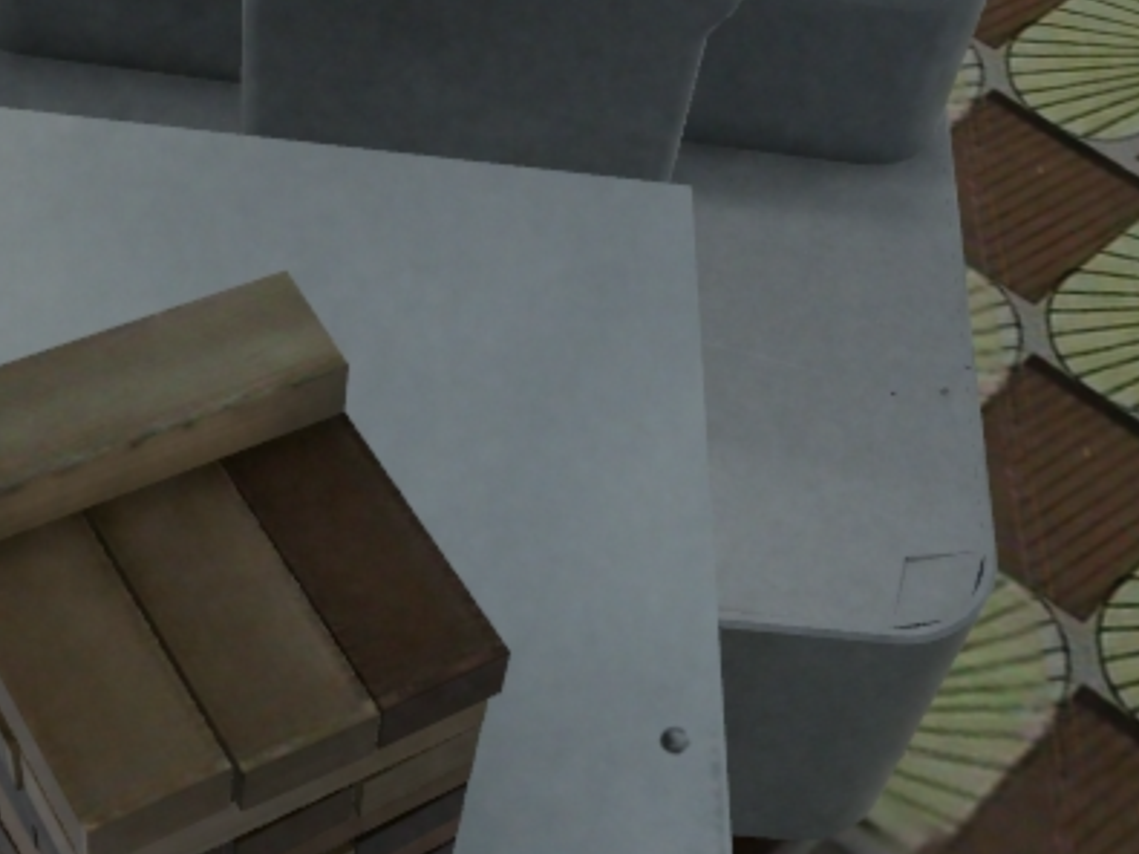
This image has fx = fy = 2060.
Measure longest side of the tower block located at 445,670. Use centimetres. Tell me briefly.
It measures roughly 5.4 cm.
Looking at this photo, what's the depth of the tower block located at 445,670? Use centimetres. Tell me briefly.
The camera is 31.5 cm from the tower block located at 445,670.
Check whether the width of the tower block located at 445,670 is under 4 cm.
yes
